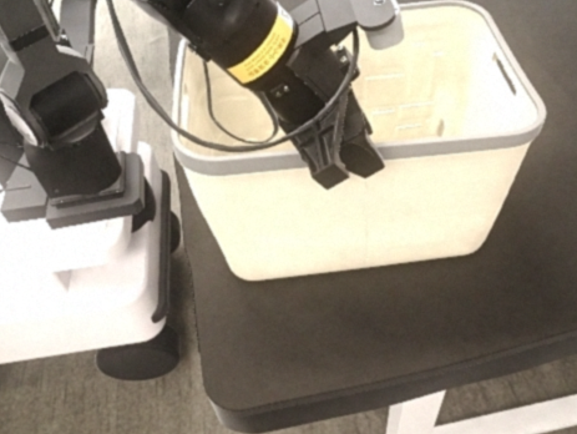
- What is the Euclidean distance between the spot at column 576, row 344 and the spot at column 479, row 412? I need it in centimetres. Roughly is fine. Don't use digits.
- seventy-three centimetres
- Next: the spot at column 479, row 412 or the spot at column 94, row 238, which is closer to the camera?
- the spot at column 94, row 238
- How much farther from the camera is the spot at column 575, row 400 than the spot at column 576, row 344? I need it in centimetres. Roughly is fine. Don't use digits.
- sixty-one centimetres
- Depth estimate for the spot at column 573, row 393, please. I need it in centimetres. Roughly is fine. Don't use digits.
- one hundred twenty-three centimetres
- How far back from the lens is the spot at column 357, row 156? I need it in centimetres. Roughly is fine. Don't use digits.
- forty-two centimetres
